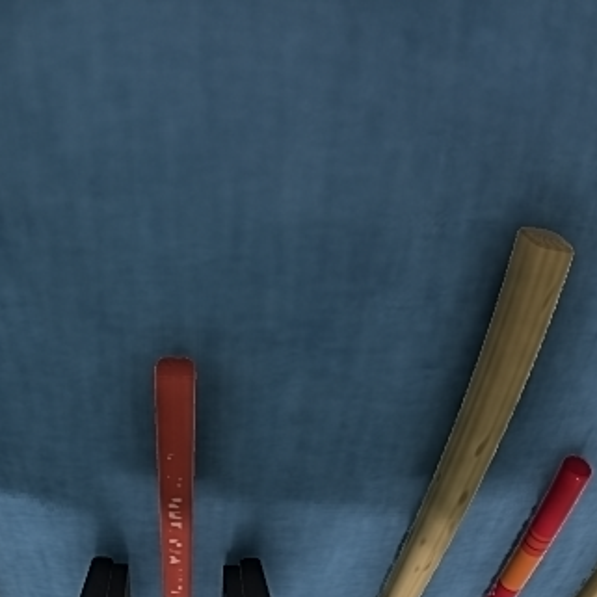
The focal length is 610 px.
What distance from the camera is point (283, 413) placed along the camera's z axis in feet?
0.302

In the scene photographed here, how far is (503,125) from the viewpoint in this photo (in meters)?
0.074

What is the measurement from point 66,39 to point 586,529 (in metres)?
0.133

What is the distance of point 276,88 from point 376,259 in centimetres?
2.6

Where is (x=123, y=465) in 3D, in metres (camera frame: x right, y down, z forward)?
(-0.028, 0.027, 0.094)

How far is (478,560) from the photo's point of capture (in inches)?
4.66

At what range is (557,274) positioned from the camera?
77 mm

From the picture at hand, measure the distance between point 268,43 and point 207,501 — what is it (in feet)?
0.242

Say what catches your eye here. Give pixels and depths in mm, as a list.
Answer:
- plain bamboo chopstick [540,261]: 76 mm
- red floral chopstick [551,519]: 106 mm

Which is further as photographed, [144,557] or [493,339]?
[144,557]

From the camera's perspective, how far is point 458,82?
2.79 inches

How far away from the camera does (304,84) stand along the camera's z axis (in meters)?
0.069

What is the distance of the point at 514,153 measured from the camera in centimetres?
7.6

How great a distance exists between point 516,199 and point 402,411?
0.122ft

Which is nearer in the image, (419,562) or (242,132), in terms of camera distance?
(242,132)

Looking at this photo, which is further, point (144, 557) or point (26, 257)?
point (144, 557)

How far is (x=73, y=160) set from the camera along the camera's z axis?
69 mm

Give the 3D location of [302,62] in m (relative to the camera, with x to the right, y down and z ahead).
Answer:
(0.001, -0.027, 0.068)
